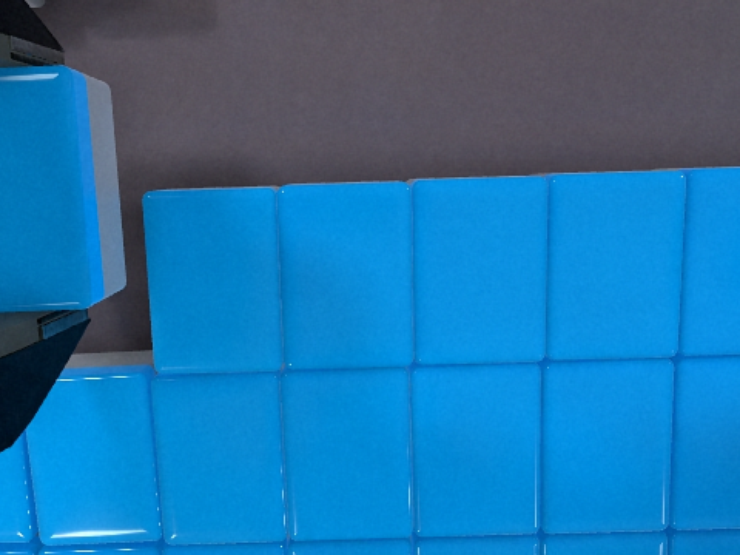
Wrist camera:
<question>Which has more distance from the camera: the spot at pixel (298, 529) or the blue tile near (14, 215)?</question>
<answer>the spot at pixel (298, 529)</answer>
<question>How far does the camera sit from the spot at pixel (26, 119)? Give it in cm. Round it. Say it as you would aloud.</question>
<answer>fourteen centimetres</answer>
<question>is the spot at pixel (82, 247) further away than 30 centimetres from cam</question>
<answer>nope</answer>
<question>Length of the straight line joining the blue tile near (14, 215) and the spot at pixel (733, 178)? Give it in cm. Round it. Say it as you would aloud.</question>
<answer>eighteen centimetres</answer>
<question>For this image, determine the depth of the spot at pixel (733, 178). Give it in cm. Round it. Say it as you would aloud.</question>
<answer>nineteen centimetres</answer>
